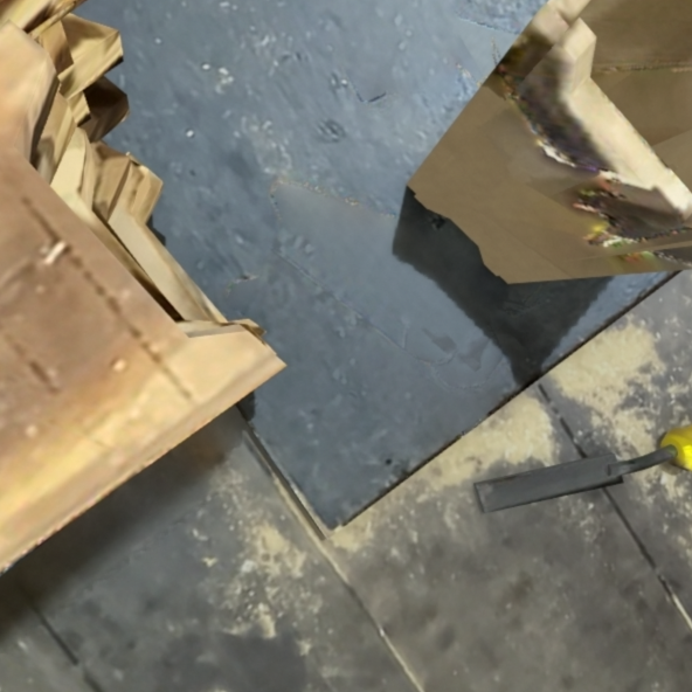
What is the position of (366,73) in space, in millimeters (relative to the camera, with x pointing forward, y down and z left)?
(374, -161, -9)

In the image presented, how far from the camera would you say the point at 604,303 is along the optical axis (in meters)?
0.41

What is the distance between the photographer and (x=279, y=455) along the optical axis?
0.35 meters

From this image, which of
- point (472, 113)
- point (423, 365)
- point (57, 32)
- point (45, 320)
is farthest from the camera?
point (423, 365)

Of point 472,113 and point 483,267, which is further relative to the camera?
point 483,267

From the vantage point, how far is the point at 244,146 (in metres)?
0.35

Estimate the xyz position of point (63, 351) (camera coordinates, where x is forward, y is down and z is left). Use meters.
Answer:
(0.143, 0.001, 0.071)

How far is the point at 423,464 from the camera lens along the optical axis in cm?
37.6

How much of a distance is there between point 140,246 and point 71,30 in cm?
8.3

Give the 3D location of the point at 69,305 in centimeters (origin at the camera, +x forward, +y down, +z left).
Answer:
(14.4, -1.0, 7.0)

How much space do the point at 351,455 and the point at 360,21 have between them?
25.7 centimetres

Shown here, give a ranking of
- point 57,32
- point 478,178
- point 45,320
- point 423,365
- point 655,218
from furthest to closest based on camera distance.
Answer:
1. point 423,365
2. point 478,178
3. point 655,218
4. point 57,32
5. point 45,320

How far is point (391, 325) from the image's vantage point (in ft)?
1.23

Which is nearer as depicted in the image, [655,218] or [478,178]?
[655,218]

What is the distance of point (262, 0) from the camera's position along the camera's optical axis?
357 millimetres

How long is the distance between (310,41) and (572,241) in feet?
0.62

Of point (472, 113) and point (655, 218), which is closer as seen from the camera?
point (655, 218)

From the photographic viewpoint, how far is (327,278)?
0.36 meters

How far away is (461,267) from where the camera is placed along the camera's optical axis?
38.7 cm

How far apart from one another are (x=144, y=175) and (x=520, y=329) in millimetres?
249

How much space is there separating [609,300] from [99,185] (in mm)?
324

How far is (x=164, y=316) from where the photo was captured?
0.15 metres

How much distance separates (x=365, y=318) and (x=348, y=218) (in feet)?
0.20
